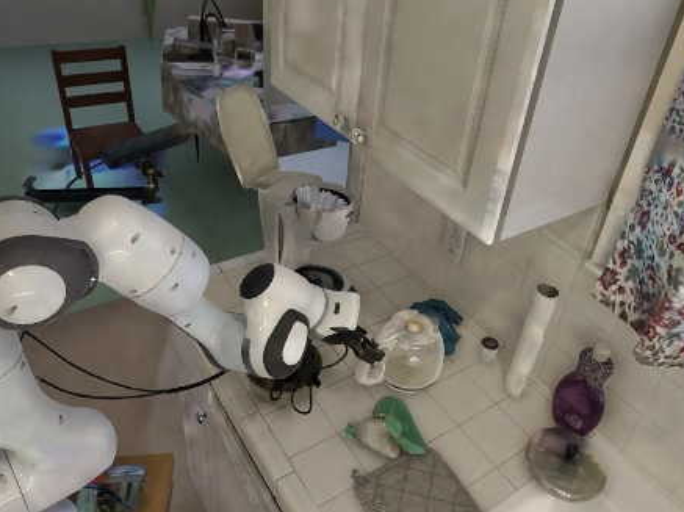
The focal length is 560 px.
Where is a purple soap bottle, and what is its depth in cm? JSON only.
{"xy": [587, 412], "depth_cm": 111.8}
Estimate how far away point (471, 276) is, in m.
1.399
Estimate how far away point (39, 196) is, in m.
1.072
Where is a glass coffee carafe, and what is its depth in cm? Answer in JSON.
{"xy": [417, 349], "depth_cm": 116.0}
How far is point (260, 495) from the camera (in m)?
1.101
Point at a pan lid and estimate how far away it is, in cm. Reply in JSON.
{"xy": [573, 467], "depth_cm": 107.4}
